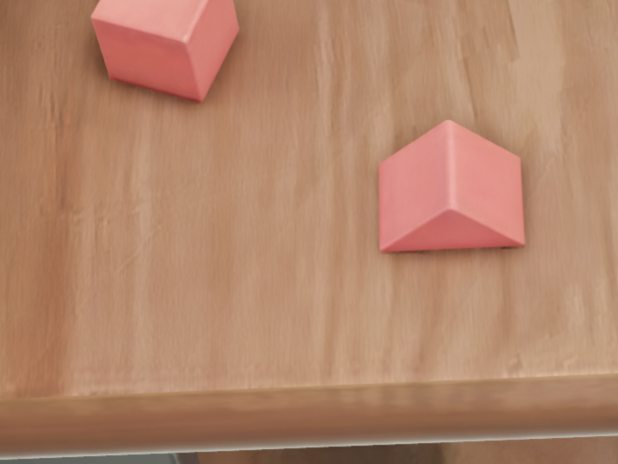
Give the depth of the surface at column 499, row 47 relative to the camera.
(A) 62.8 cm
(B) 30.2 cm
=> A
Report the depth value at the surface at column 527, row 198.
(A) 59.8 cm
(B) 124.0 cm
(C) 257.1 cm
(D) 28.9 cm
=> A
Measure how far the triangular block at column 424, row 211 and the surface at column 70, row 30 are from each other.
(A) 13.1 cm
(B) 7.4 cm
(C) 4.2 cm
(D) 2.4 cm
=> A
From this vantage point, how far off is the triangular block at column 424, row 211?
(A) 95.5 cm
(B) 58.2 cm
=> B
